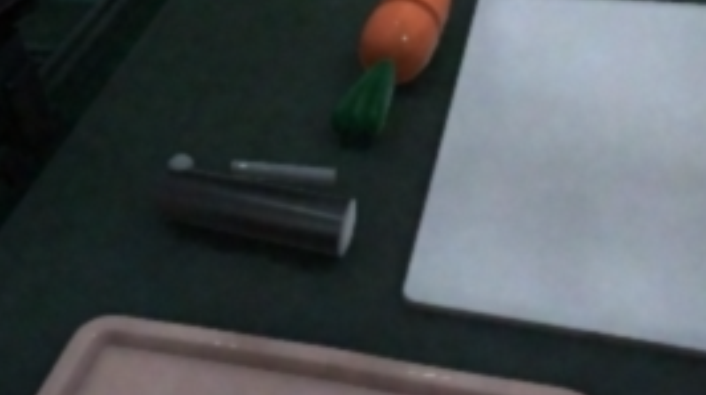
What depth does the camera see the orange toy carrot seen at (407,11) at? Use inches.
~19.6 inches
What is the Euclidean distance between the dark grey cylinder seen at (197,189) and the orange toy carrot seen at (407,11)? Use inches.
~6.8 inches
Is the spot at pixel (516,298) more distant from the camera than 9 inches? Write 1 for yes and 0 for no.
1
For this image, is the dark grey cylinder seen at (197,189) less than 40 inches away from the camera? Write 1 for yes and 0 for no.
1
